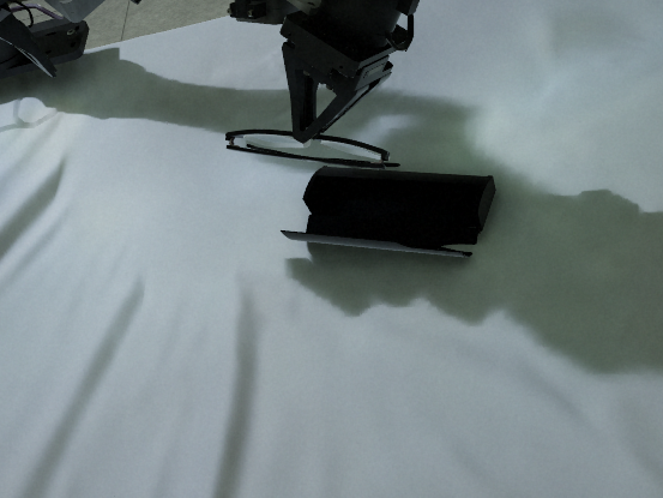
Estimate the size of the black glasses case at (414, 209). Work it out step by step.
Actual size ~ 16.6 cm
Opposite edges: (303, 199), (486, 217)
Apparent size = sqrt((486 - 303)**2 + (217 - 199)**2) = 184 px
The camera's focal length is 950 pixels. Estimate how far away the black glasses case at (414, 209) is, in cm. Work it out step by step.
Depth = focal length * actual size / apparent size = 950 * 16.6 / 184 = 85.7 cm
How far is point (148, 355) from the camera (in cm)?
79.8
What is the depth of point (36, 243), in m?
0.938
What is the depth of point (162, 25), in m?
2.223
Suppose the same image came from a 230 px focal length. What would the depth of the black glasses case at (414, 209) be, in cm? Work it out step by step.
Depth = focal length * actual size / apparent size = 230 * 16.6 / 184 = 20.8 cm
